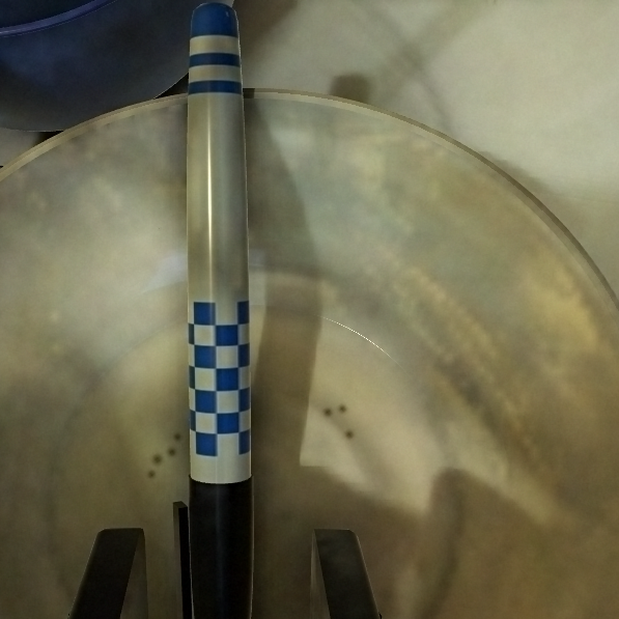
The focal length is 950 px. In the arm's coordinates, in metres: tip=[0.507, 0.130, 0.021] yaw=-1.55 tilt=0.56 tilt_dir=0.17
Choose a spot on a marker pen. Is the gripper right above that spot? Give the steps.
Marker pen: at (230, 413)
Going straight down, the gripper lands at: (250, 595)
Offset right in the image ≈ -0.002 m
Offset up in the image ≈ 0.032 m
Image right, in the arm's axes = (cos(yaw), sin(yaw)) = (cos(-1.55), sin(-1.55)) = (0.021, -1.000)
Image up, in the arm's axes = (-sin(yaw), cos(yaw)) = (1.000, 0.021)
Move = offset right × image right + offset up × image up = -0.002 × (0.021, -1.000) + 0.032 × (1.000, 0.021) = (0.032, 0.003) m
New position = tip + move = (0.507, 0.130) + (0.032, 0.003) = (0.539, 0.133) m
Distance to move = √(0.032² + 0.003²) = 0.032 m
Lined up (within 0.02 m)? 0.032 ≥ 0.02, so no
